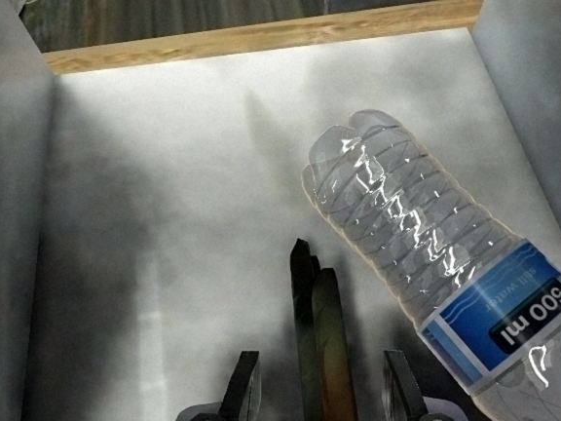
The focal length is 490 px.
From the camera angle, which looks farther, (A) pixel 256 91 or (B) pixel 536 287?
(A) pixel 256 91

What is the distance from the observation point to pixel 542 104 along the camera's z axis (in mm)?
268

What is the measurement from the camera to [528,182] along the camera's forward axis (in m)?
0.283

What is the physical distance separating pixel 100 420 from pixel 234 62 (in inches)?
9.05

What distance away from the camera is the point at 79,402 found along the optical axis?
237 millimetres

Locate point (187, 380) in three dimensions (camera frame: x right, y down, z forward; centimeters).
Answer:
(-4.4, 8.2, 24.0)

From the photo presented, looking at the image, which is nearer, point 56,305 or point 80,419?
point 80,419

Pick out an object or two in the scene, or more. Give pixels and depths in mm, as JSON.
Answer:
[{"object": "clear plastic bottle", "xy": [401, 210], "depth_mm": 213}]

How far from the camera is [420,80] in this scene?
1.065ft

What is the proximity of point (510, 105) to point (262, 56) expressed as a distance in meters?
0.167

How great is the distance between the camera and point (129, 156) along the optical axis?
30.4 cm

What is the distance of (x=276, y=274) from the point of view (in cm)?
26.3

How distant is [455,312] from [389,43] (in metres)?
0.217

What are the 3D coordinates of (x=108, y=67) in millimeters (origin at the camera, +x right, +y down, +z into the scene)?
(-263, -219, 774)

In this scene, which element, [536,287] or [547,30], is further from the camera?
[547,30]

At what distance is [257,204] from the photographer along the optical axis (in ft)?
0.933

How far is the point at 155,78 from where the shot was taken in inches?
13.16

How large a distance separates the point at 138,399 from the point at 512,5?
0.297 meters
